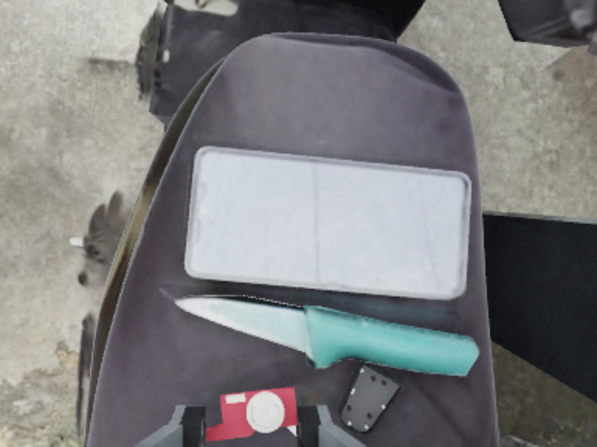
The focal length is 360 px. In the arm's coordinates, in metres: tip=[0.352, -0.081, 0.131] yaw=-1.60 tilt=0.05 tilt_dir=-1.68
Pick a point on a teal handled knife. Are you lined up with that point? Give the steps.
Teal handled knife: at (408, 351)
Going straight down, the gripper lands at: (249, 377)
Gap right in the picture ≈ 0.090 m
Gap up in the picture ≈ 0.020 m
Picture right, in the arm's axes = (cos(yaw), sin(yaw)) = (cos(-1.60), sin(-1.60)) = (-0.029, -1.000)
Picture up, in the arm's axes = (-sin(yaw), cos(yaw)) = (1.000, -0.029)
Move = gap right × picture right + gap up × picture up = 0.090 × (-0.029, -1.000) + 0.020 × (1.000, -0.029) = (0.017, -0.091) m
Goal = tip + move = (0.352, -0.081) + (0.017, -0.091) = (0.369, -0.172) m
Distance to move = √(0.017² + (-0.091)²) = 0.093 m
Lined up (within 0.02 m)? 0.093 ≥ 0.02, so no
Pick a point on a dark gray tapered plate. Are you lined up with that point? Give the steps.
Dark gray tapered plate: at (358, 415)
Going straight down, the gripper lands at: (249, 377)
Gap right in the picture ≈ 0.065 m
Gap up in the picture ≈ -0.020 m
Picture right, in the arm's axes = (cos(yaw), sin(yaw)) = (cos(-1.60), sin(-1.60)) = (-0.029, -1.000)
Picture up, in the arm's axes = (-sin(yaw), cos(yaw)) = (1.000, -0.029)
Move = gap right × picture right + gap up × picture up = 0.065 × (-0.029, -1.000) + (-0.020) × (1.000, -0.029) = (-0.022, -0.064) m
Goal = tip + move = (0.352, -0.081) + (-0.022, -0.064) = (0.330, -0.145) m
Distance to move = √((-0.022)² + (-0.064)²) = 0.068 m
Lined up (within 0.02 m)? 0.068 ≥ 0.02, so no
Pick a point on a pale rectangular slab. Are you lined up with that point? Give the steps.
Pale rectangular slab: at (273, 225)
Going straight down, the gripper lands at: (249, 377)
Gap right in the picture ≈ 0.013 m
Gap up in the picture ≈ 0.091 m
Picture right, in the arm's axes = (cos(yaw), sin(yaw)) = (cos(-1.60), sin(-1.60)) = (-0.029, -1.000)
Picture up, in the arm's axes = (-sin(yaw), cos(yaw)) = (1.000, -0.029)
Move = gap right × picture right + gap up × picture up = 0.013 × (-0.029, -1.000) + 0.091 × (1.000, -0.029) = (0.091, -0.016) m
Goal = tip + move = (0.352, -0.081) + (0.091, -0.016) = (0.443, -0.097) m
Distance to move = √(0.091² + (-0.016)²) = 0.092 m
Lined up (within 0.02 m)? 0.092 ≥ 0.02, so no
